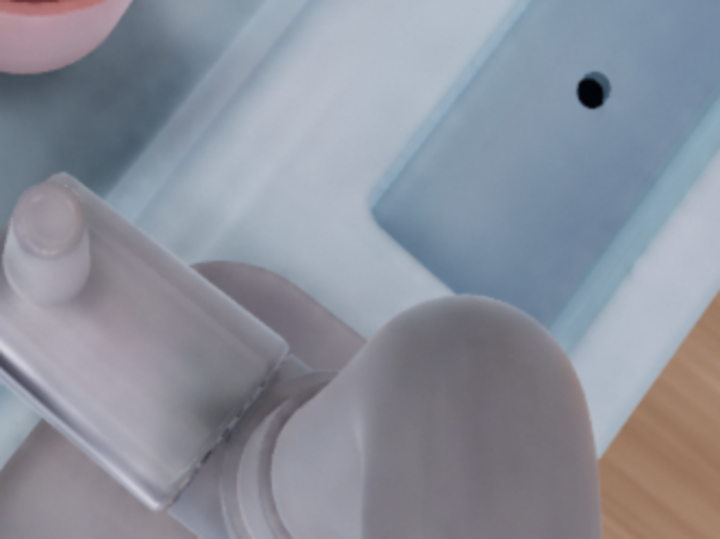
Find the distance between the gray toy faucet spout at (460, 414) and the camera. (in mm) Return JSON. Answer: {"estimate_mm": 221}
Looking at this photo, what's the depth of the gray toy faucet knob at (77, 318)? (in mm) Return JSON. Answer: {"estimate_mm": 321}
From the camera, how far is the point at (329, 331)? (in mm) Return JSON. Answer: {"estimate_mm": 366}
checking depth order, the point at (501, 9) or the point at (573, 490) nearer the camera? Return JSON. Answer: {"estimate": "point at (573, 490)"}
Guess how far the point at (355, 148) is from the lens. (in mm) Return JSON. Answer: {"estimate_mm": 382}
